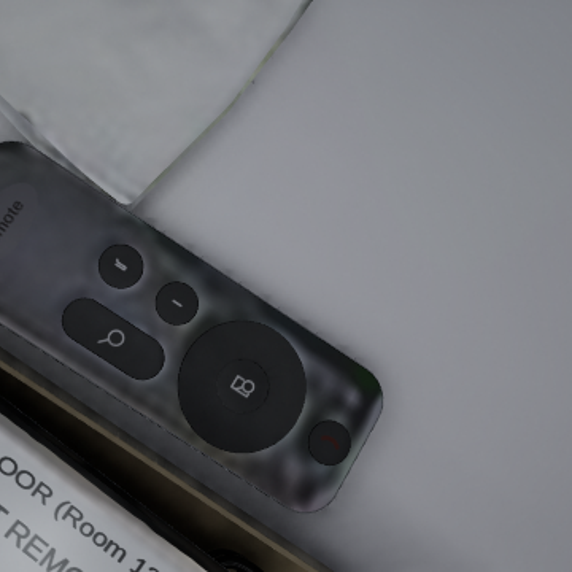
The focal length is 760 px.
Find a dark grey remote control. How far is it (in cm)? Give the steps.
Location: (134, 307)
Edge pixels: (109, 394), (200, 257)
Apparent span = √((200 − 109)² + (394 − 257)²) = 164 px
Real span ≈ 4.8 cm
Distance from the camera = focal length × real span / apparent span = 760 × 4.8 / 164 = 22.2 cm
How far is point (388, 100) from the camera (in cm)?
25.4
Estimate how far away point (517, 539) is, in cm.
24.1
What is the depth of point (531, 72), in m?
0.27
